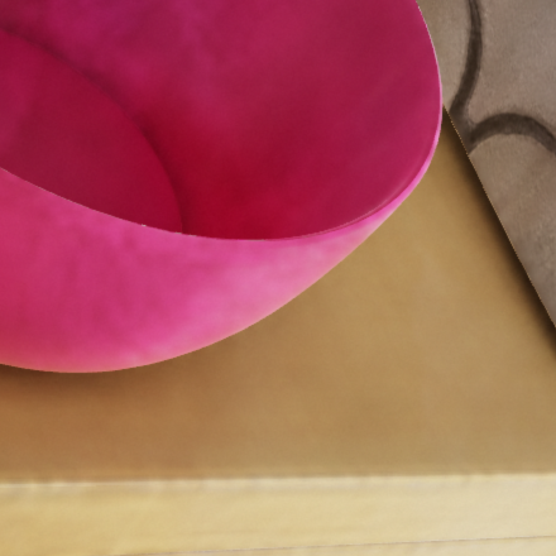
The spot at pixel (306, 13) is at a depth of 356 mm.
Compared with the spot at pixel (142, 334), the spot at pixel (315, 541) is farther from the lens by 58 mm.
Between the spot at pixel (34, 444) and the spot at pixel (545, 470), the lens is nearest to the spot at pixel (34, 444).
The image puts the spot at pixel (39, 77) at a depth of 361 mm.
The range from the camera to the spot at pixel (94, 18) is 370 mm.
A string stretched from the spot at pixel (545, 470) to the spot at pixel (142, 334) would measure 102 mm.
